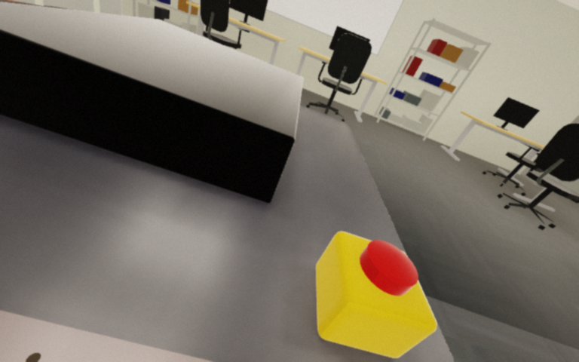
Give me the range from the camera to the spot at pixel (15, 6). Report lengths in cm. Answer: 27.3
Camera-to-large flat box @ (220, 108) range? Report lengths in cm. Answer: 23.7
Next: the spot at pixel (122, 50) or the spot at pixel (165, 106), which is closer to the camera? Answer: spot at pixel (165, 106)
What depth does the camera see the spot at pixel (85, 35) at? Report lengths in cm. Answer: 27.4
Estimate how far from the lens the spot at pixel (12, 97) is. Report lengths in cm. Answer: 23.7
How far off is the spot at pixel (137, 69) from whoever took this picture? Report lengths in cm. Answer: 24.4
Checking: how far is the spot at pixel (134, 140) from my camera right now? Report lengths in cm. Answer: 25.2
